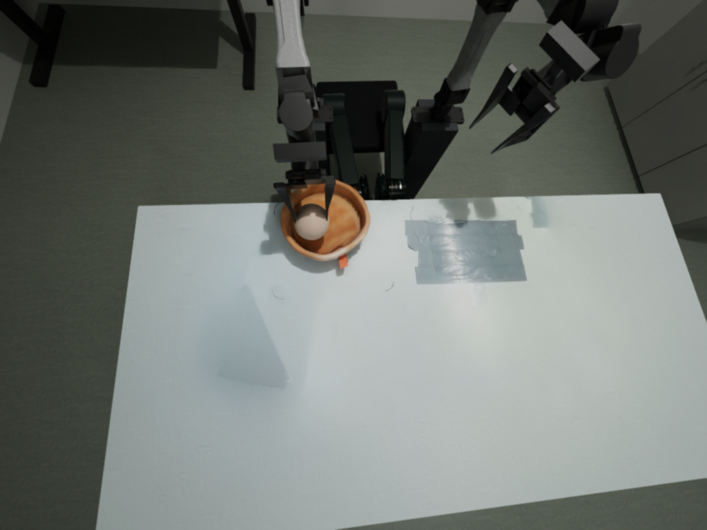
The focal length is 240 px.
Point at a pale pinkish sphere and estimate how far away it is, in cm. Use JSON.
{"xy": [309, 230], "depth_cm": 56.6}
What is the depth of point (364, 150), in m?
1.182
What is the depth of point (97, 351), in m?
1.277
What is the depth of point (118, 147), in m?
1.528
